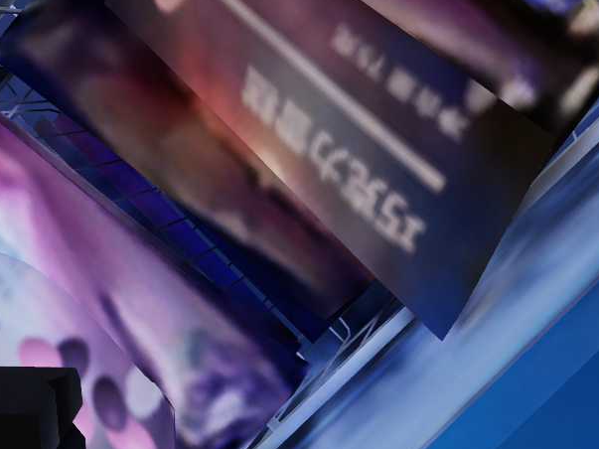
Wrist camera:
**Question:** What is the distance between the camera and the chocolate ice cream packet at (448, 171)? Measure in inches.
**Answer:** About 12.4 in

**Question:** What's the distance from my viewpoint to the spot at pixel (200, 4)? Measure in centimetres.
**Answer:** About 33.9 cm

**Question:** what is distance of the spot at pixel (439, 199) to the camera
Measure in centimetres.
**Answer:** About 31.5 cm

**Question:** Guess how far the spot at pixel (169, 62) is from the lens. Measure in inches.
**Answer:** About 14.0 in

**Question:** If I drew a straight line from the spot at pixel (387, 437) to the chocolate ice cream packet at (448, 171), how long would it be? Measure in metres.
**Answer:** About 0.085 m

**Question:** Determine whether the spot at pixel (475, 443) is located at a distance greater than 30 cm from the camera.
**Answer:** No

